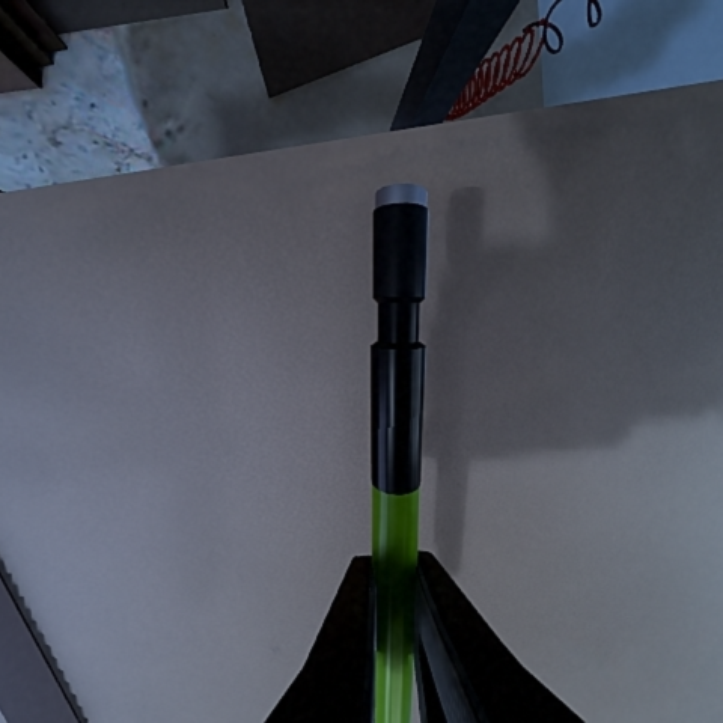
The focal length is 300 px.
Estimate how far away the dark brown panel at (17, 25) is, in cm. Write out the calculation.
Real size ≈ 8.2 cm
Edge pixels: (7, 36), (34, 9)
Apparent size = √((34 − 7)² + (36 − 9)²) = 38 px
Distance from the camera = focal length × real size / apparent size = 300 × 8.2 / 38 = 64.7 cm
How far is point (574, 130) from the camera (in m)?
0.10
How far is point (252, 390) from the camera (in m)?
0.10
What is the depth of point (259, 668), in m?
0.12
